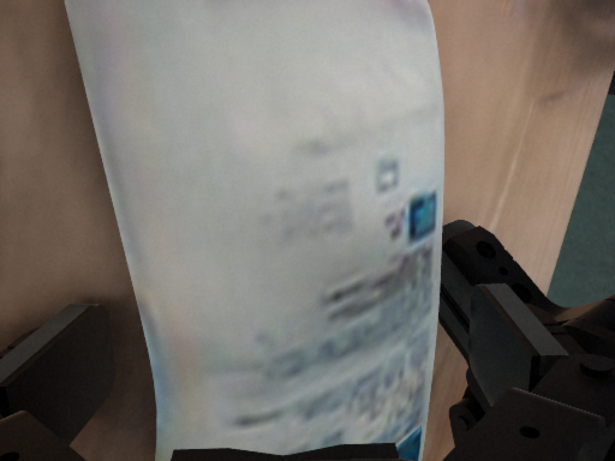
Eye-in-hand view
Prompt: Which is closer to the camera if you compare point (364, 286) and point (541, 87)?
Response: Point (364, 286).

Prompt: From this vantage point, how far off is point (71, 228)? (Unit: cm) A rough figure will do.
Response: Approximately 14cm.

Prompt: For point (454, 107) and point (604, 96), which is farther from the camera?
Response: Point (604, 96).

